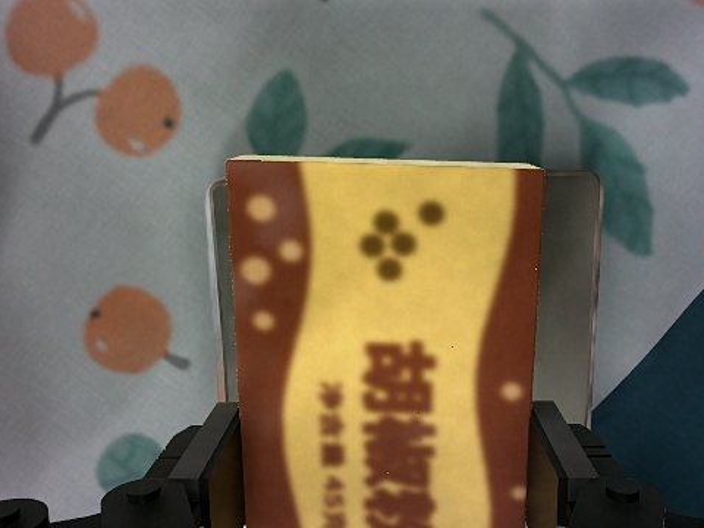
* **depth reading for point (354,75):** 19.3 cm
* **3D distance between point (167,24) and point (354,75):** 5.0 cm
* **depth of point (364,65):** 19.2 cm
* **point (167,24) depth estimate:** 19.1 cm
